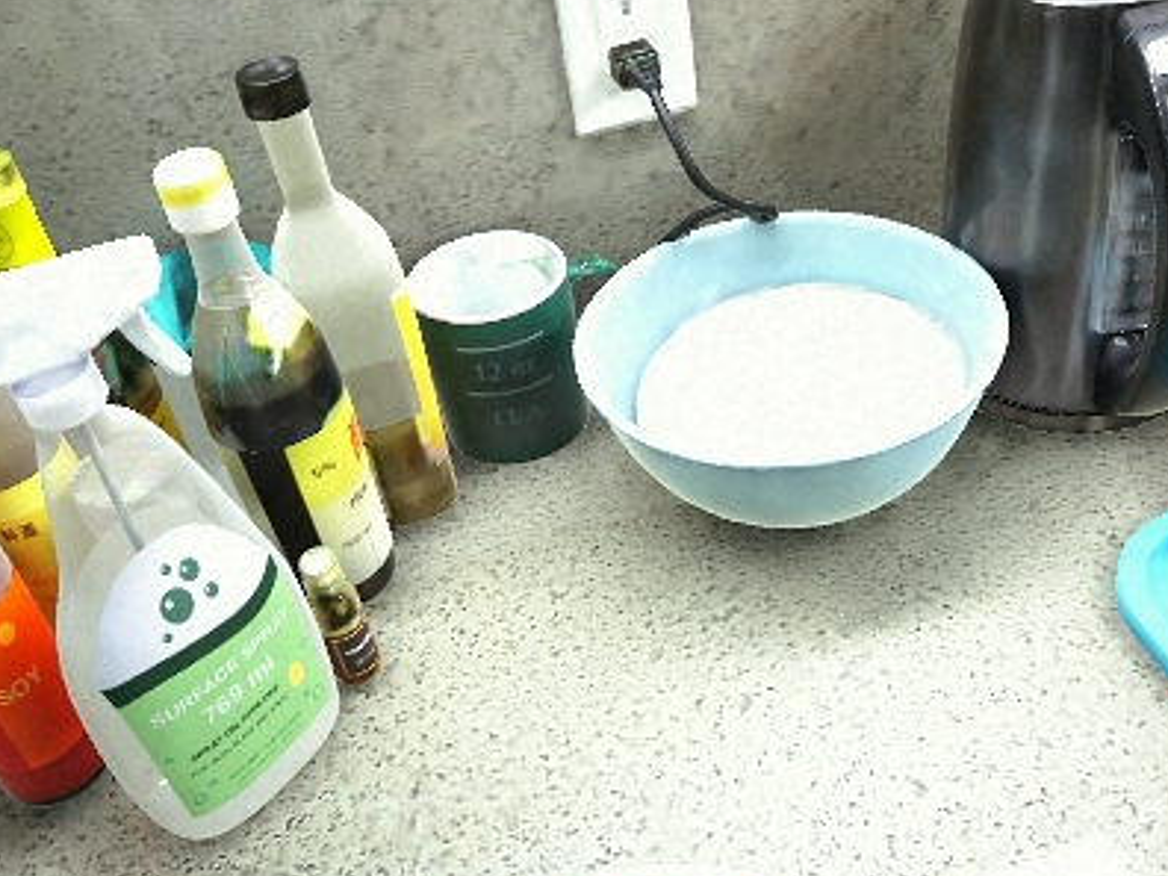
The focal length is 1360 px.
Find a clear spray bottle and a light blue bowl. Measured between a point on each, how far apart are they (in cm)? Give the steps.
Clear spray bottle: at (160, 553), depth ≈ 54.9 cm
Light blue bowl: at (603, 367), depth ≈ 73.0 cm
Gap in the image plane ≈ 20.1 cm
Depth gap = 73.0 − 54.9 = 18.1 cm
Distance = √(gap in the image plane² + depth gap²) = √(20.1² + 18.1²) = 27.0 cm
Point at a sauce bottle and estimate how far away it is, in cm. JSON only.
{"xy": [1, 697], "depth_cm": 59.9}
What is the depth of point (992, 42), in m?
0.646
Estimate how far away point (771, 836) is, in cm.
58.9
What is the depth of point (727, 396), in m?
0.772
